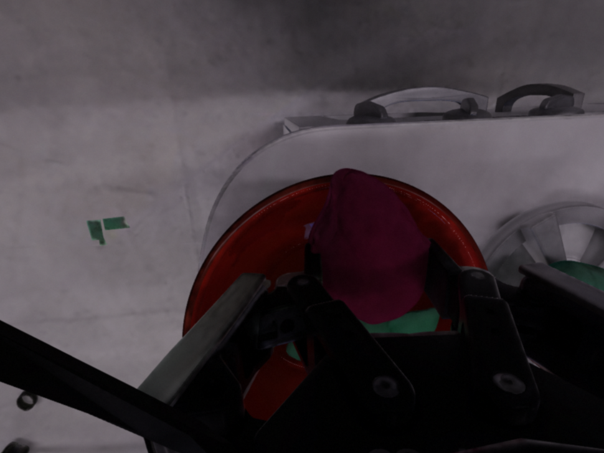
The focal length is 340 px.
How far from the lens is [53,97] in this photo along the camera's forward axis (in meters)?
0.580

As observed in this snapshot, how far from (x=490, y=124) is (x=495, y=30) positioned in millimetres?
522

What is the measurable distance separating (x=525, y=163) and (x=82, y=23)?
65.4 cm

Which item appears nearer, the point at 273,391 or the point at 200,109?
the point at 273,391

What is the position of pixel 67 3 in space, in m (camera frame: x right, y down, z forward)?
(-0.365, -0.345, 0.541)

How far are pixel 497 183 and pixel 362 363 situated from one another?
21.1cm

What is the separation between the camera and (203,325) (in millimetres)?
96

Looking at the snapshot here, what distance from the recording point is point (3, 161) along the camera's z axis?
60.5 cm

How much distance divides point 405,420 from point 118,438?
1034 millimetres

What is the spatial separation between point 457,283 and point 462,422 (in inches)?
2.49

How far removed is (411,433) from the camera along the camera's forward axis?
67mm

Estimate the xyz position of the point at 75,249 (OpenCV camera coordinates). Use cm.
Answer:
(-44.7, 4.7, 66.8)

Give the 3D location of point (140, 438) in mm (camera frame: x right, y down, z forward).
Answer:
(-410, 540, 842)

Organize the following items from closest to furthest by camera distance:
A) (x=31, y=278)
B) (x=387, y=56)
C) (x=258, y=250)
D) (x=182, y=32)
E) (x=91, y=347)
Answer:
1. (x=258, y=250)
2. (x=182, y=32)
3. (x=387, y=56)
4. (x=31, y=278)
5. (x=91, y=347)

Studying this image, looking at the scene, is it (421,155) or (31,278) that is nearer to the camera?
(421,155)

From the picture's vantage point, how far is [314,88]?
61.5 centimetres

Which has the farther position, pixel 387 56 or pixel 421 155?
pixel 387 56

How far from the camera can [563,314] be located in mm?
113

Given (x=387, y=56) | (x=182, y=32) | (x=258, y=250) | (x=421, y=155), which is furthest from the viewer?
(x=387, y=56)

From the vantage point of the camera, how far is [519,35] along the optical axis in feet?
2.034

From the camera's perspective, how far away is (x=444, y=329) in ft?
0.660

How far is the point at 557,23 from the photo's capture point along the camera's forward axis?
0.619m

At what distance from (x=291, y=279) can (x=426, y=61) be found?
62.4 cm
